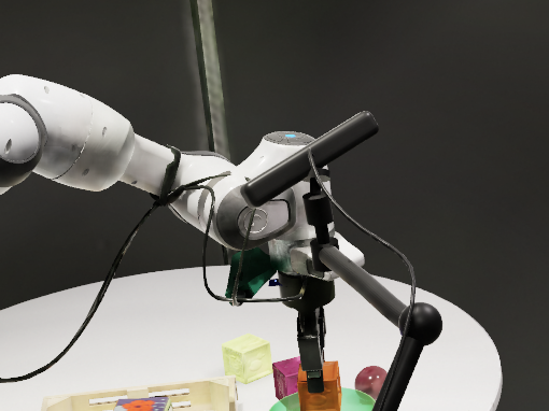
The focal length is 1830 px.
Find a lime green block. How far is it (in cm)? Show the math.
Location: (243, 357)
Opposite edges: (223, 361), (271, 355)
Size in the image = sqrt((271 - 223)^2 + (361 - 355)^2) = 48 px
Real size ≈ 7.4 cm
Depth = focal length * real size / size in the image = 1830 * 7.4 / 48 = 282.1 cm
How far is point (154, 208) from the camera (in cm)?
237.5
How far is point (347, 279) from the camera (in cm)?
195.2
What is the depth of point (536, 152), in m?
3.511
